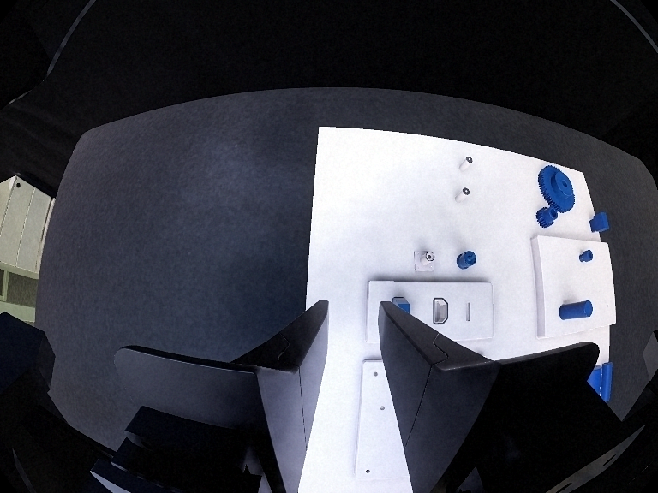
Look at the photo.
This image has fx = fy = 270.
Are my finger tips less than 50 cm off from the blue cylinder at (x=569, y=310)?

Yes.

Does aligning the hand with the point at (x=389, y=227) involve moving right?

Yes.

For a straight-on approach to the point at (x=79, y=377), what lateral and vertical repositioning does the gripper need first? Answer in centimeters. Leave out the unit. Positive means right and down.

(-30.1, 14.4)

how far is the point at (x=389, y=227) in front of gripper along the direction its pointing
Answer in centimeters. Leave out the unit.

14.1

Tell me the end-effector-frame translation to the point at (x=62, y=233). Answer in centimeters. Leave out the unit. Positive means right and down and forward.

(-37.4, -0.4, 13.0)

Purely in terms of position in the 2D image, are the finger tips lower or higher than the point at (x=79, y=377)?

Higher.

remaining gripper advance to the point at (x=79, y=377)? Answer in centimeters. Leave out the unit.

3.9

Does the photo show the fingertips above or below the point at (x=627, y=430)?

Above.

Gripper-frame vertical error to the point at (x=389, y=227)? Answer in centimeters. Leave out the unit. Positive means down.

-0.4

